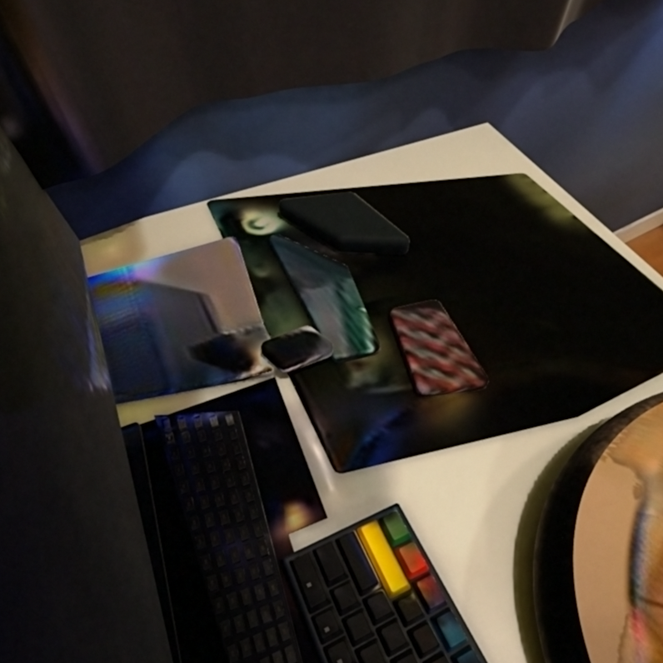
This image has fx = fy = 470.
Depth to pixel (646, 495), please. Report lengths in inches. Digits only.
13.8

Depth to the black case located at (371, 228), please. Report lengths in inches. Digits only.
22.2

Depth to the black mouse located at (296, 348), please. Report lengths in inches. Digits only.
18.5

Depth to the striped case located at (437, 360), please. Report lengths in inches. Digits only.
18.8

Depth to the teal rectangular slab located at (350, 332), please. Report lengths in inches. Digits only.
19.6

